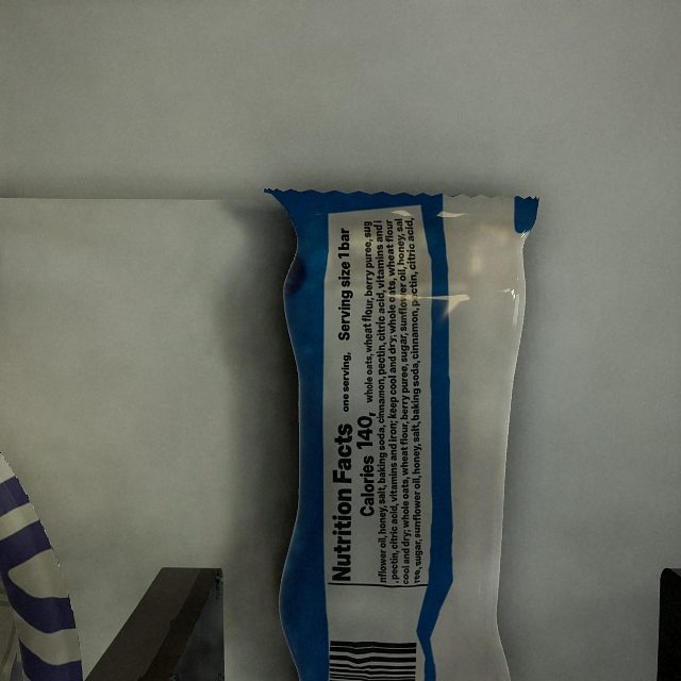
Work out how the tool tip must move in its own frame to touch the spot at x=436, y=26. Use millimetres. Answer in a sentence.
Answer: Measured from the fingertips in the tool frame, the spot at x=436, y=26 lies 6 millimetres to the right, 97 millimetres up and 49 millimetres forward.
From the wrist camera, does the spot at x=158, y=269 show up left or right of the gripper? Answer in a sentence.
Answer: To reach the spot at x=158, y=269, the hand has to go left.
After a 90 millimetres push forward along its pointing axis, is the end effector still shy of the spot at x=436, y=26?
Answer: No
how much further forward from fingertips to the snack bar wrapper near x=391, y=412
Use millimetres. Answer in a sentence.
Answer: The forward distance from the fingertips along the gripper's axis to the snack bar wrapper near x=391, y=412 is 40 millimetres.
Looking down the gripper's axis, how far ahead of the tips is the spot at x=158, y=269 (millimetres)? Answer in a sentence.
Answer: In the pointing direction, the distance still to close between the jaws and the spot at x=158, y=269 is 51 millimetres.
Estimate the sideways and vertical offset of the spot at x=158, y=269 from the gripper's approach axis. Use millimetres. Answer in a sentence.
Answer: The in-plane displacement from the gripper axis to the spot at x=158, y=269 amounts to 49 millimetres to the left and 50 millimetres up.
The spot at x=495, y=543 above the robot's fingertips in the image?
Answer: Yes.
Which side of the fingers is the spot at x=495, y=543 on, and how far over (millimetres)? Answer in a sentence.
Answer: The lateral move that lines the hand up with the spot at x=495, y=543 is 18 millimetres to the right.
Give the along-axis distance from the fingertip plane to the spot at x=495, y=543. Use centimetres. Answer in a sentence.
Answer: The gripper's remaining advance to be level with the spot at x=495, y=543 is 4.5 centimetres.
